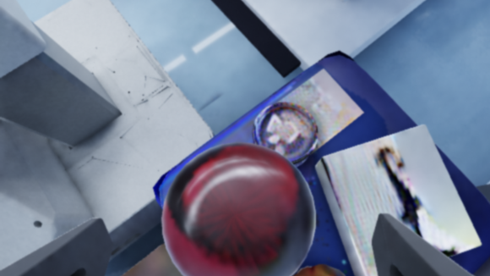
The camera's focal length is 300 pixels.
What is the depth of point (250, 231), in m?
0.116
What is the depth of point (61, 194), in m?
0.511
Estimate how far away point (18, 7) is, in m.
0.375
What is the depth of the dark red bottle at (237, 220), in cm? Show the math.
Real size ≈ 6.4 cm
Edges: (183, 275), (293, 165)
Size in pixels = sqrt((293 - 183)^2 + (275 - 165)^2) = 156 px
Distance = focal length * real size / size in pixels = 300 * 6.4 / 156 = 12.3 cm
